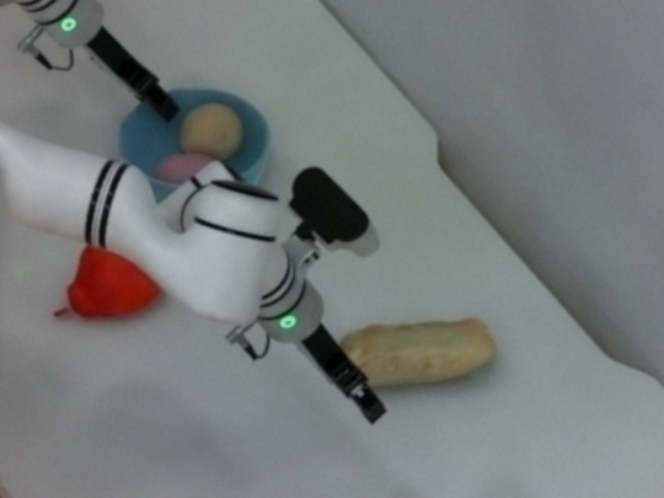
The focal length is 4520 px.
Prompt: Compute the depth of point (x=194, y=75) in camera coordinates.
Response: 4.63 m

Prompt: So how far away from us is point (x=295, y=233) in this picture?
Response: 3.90 m

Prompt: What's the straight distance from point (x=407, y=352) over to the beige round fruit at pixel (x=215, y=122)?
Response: 0.35 m

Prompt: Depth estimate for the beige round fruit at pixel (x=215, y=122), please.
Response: 4.46 m

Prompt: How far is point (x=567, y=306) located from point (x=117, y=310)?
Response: 0.44 m

